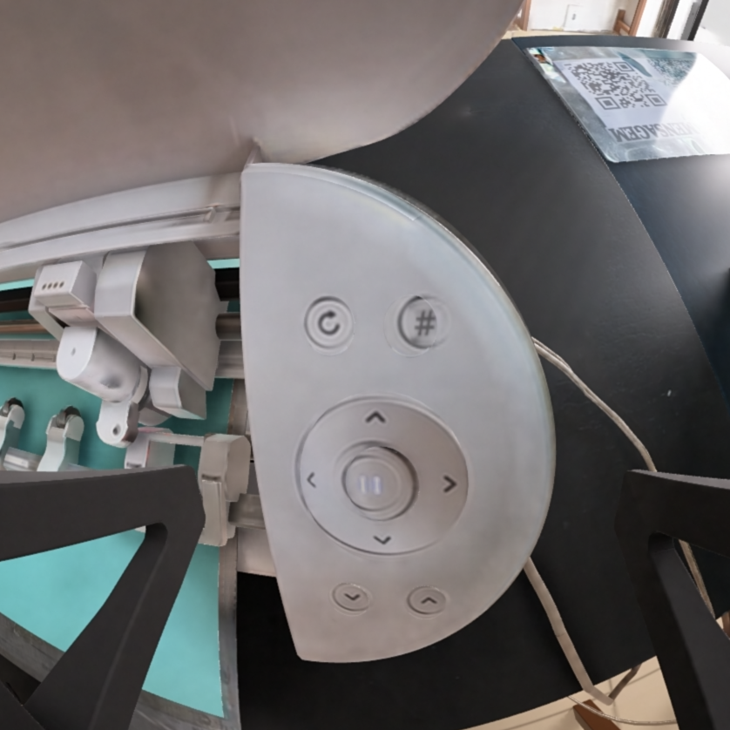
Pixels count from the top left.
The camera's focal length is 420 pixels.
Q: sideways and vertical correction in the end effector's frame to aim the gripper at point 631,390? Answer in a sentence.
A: To line the gripper up with point 631,390 in its own frame, it should move 0.102 m right and 0.011 m down.
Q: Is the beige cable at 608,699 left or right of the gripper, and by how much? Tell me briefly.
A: 0.089 m right, roughly.
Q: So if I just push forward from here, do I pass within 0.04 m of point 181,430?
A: No
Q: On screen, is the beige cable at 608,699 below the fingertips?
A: Yes.
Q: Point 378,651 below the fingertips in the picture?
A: Yes.
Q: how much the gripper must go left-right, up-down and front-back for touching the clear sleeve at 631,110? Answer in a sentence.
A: It's 0.160 m right, 0.170 m up and 0.219 m forward.
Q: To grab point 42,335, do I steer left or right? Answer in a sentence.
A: The answer is left.
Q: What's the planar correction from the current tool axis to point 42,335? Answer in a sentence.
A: In gripper coordinates, pointing the fingers straight at point 42,335 calls for a shift of 0.180 m left and 0.022 m up.
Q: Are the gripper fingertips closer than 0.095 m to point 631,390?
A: No
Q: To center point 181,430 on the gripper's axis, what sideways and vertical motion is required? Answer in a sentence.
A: The in-plane displacement from the gripper axis to point 181,430 amounts to 0.091 m left and 0.014 m down.
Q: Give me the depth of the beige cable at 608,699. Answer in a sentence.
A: It's roughly 0.130 m from the lens.
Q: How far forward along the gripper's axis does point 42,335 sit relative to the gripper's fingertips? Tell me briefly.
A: Around 0.069 m forward.
